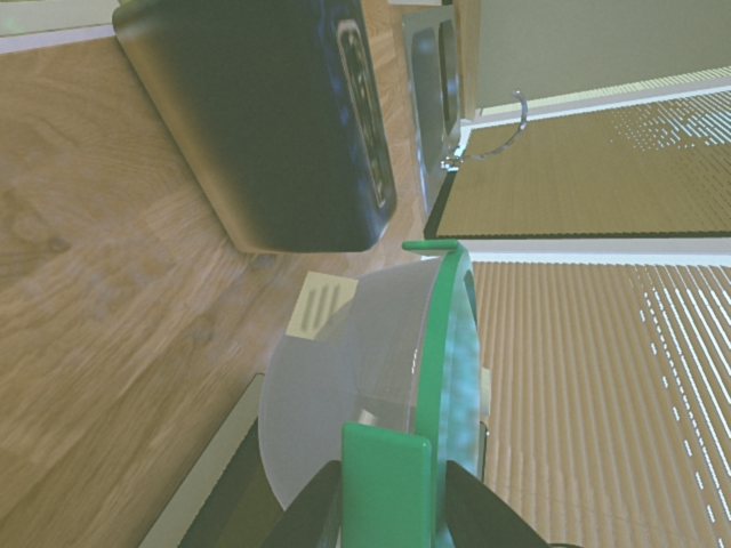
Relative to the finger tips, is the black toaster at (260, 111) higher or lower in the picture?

Higher.

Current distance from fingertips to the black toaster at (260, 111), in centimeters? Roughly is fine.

23 cm.

